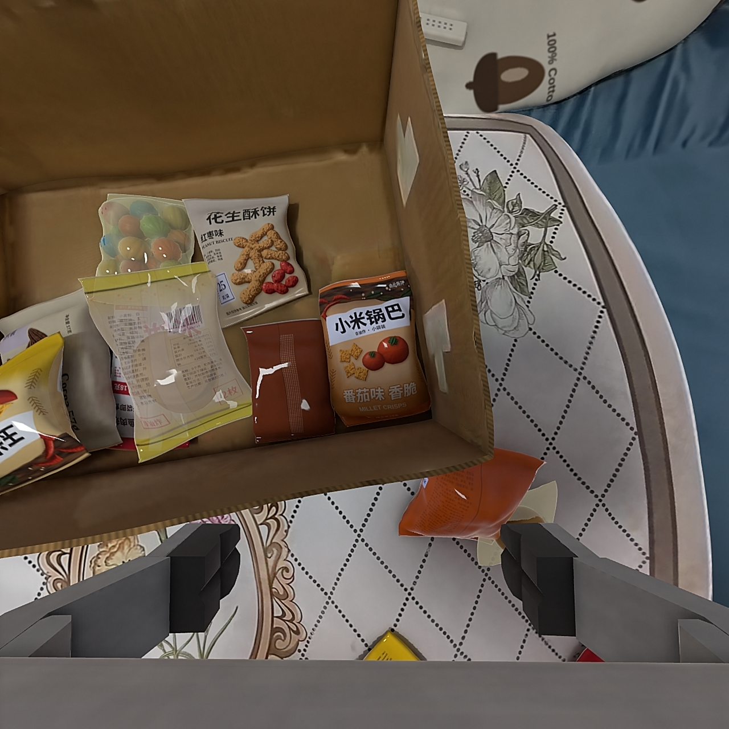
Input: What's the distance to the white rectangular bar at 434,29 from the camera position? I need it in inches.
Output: Estimated at 22.4 inches.
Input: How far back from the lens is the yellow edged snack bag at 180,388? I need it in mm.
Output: I'd estimate 175 millimeters.
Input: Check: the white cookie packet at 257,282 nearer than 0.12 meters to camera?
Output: nope
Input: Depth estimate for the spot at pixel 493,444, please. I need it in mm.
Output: Somewhere near 115 millimeters.
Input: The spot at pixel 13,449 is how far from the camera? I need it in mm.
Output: 159 millimeters, roughly.
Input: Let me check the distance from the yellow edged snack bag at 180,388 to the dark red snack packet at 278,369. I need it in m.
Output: 0.063 meters or so.
